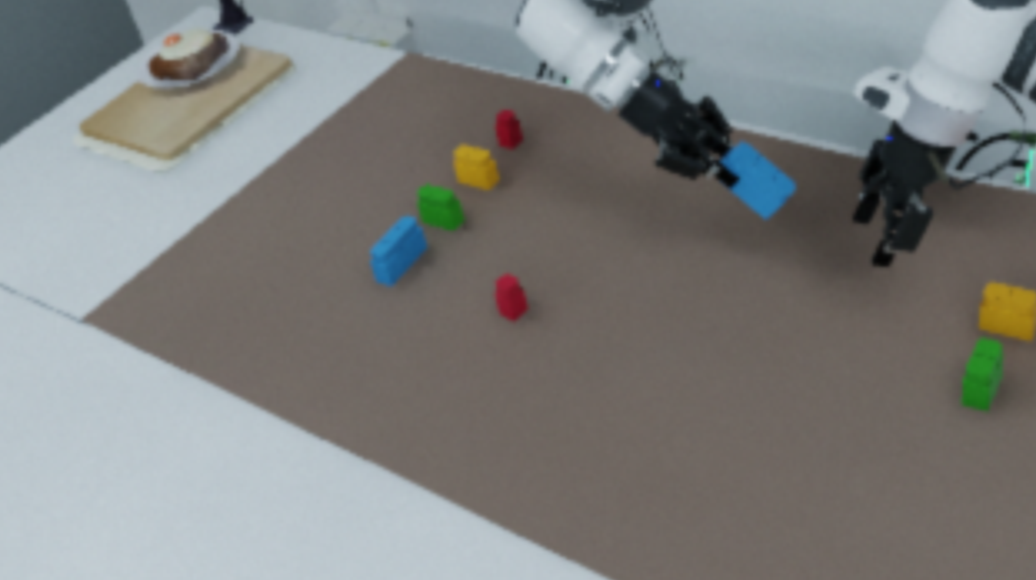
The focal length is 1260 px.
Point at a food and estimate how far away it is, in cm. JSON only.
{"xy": [201, 51], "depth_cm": 232.7}
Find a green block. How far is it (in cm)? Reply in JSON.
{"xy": [981, 371], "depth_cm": 140.6}
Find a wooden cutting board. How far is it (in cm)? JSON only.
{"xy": [168, 141], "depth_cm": 219.6}
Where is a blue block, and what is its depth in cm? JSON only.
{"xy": [767, 195], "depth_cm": 158.3}
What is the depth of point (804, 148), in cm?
187.6
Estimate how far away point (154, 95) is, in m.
2.338
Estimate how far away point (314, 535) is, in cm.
148.2
